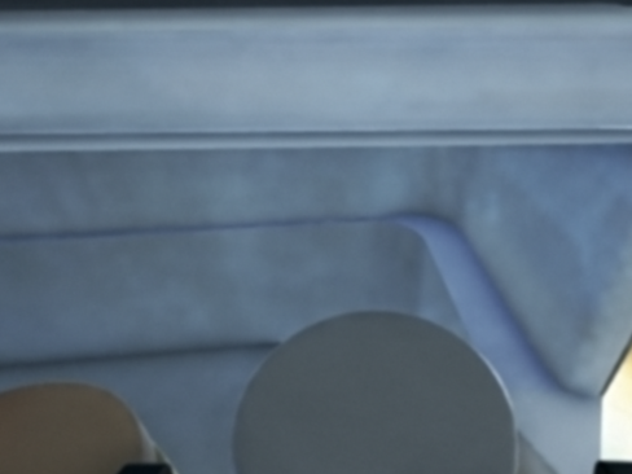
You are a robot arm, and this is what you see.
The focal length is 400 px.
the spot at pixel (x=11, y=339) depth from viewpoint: 279 millimeters
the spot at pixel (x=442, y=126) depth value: 80 millimeters
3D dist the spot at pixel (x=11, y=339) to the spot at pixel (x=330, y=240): 211 millimeters
